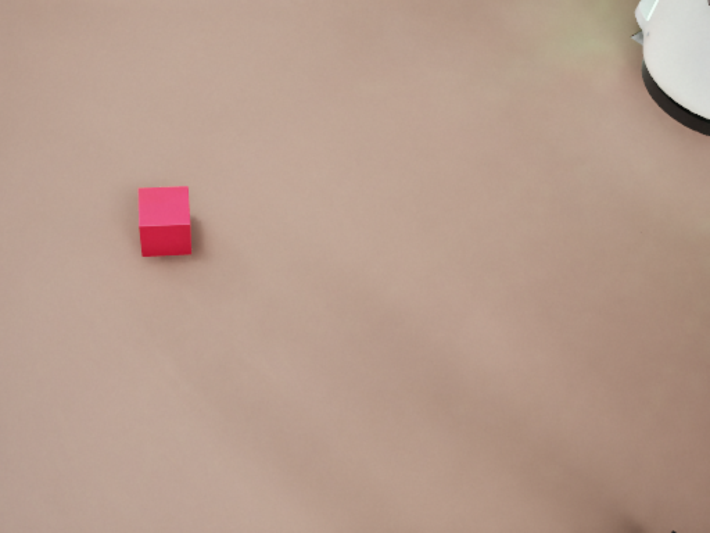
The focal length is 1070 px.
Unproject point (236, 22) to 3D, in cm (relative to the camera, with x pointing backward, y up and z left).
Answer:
(-92.1, 21.0, 10.2)

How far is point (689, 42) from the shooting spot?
859 millimetres

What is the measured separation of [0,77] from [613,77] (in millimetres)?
513

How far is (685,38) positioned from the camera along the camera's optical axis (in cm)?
86.2

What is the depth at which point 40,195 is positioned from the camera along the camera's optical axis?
78.9 cm

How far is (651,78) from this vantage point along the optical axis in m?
0.911

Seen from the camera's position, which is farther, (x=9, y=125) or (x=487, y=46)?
(x=487, y=46)

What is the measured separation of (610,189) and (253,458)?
36.5 cm

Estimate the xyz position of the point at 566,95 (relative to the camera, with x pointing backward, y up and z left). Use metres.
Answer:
(-0.907, 0.145, -0.180)

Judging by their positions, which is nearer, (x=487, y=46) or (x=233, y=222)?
(x=233, y=222)

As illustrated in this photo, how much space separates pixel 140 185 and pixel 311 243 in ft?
0.451

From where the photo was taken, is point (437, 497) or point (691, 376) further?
point (691, 376)

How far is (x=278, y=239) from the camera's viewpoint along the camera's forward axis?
78.5cm

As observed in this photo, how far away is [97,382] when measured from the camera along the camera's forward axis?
70.1 cm

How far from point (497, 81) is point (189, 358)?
372 mm

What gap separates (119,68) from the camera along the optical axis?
0.874m

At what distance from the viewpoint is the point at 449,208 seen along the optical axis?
2.686 ft
